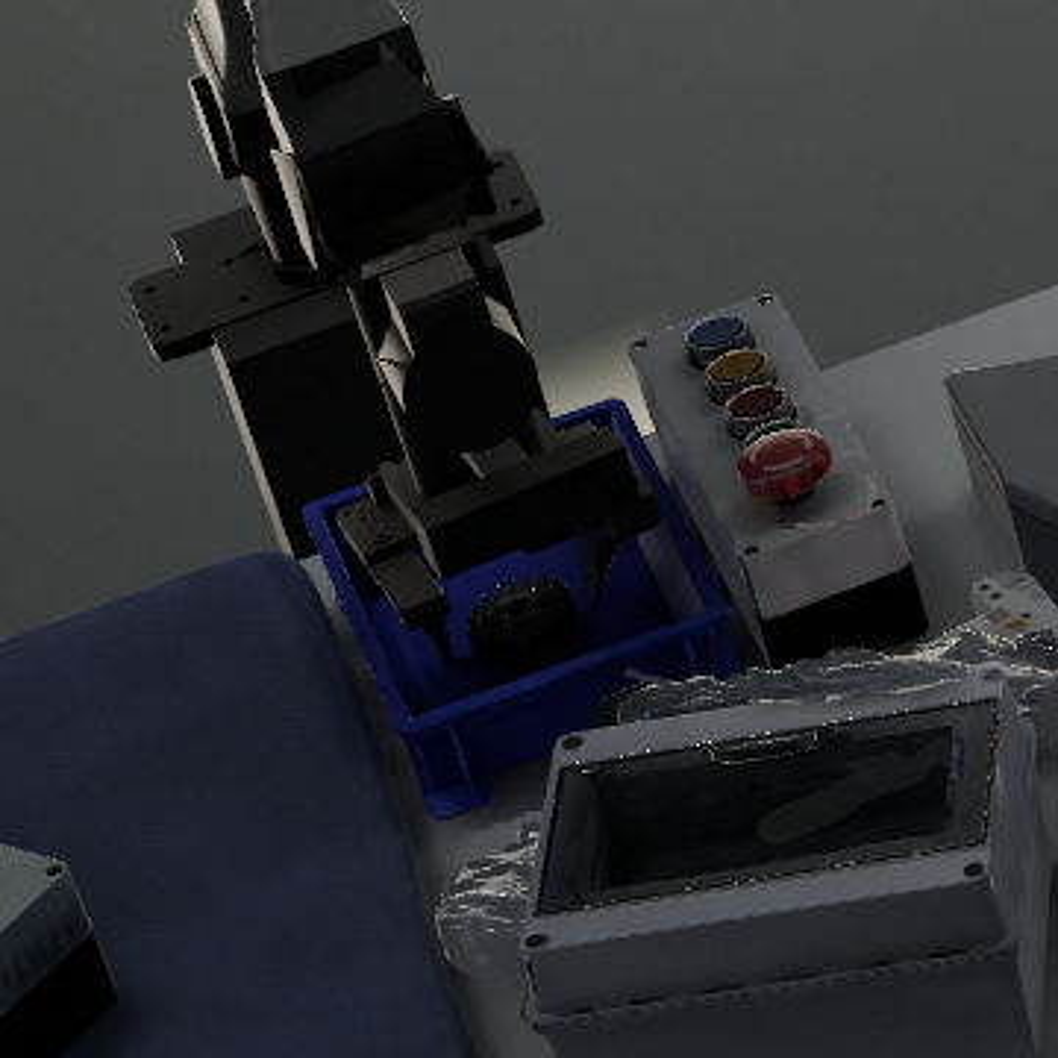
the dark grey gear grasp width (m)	0.05
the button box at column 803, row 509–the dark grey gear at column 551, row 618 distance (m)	0.14
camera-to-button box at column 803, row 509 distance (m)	2.98
